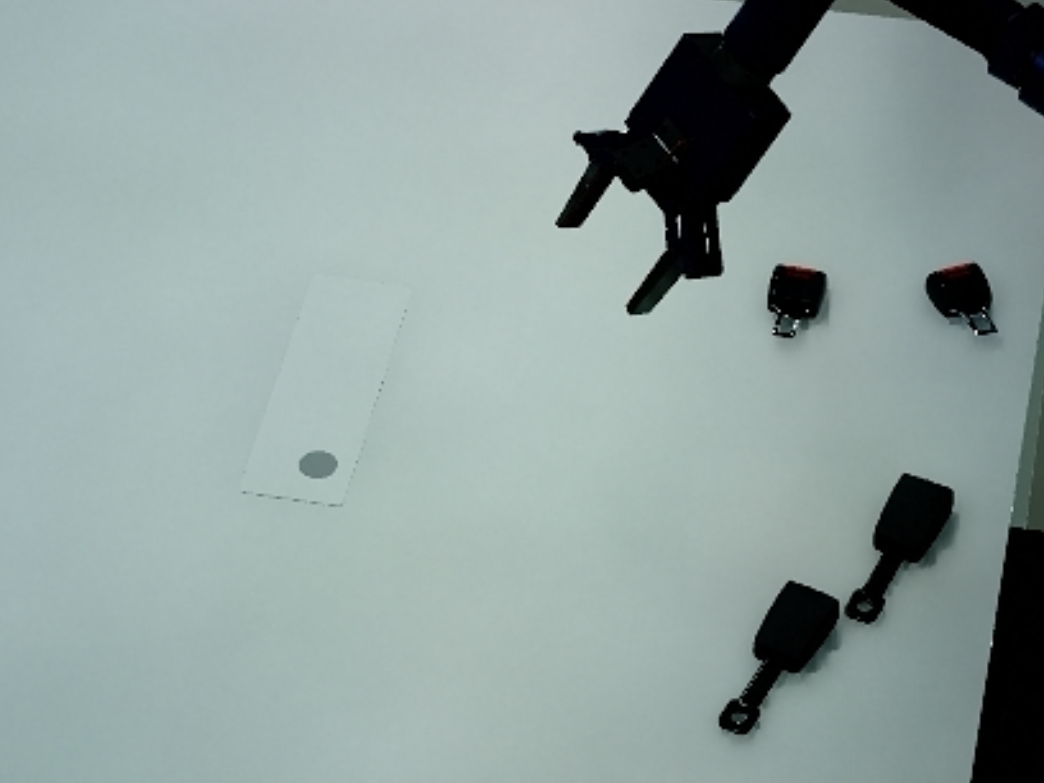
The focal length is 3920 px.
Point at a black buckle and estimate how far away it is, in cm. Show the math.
Position in the image: (945, 285)
Edge pixels: (936, 309), (992, 295)
Apparent size = sqrt((992 - 936)**2 + (309 - 295)**2) = 58 px
Real size ~ 5.3 cm
Distance from the camera = focal length * real size / apparent size = 3920 * 5.3 / 58 = 358.2 cm
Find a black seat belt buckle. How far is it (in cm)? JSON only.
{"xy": [794, 625], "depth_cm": 332.0}
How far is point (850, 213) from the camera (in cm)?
374.1
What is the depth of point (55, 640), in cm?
335.6
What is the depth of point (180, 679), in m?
3.32
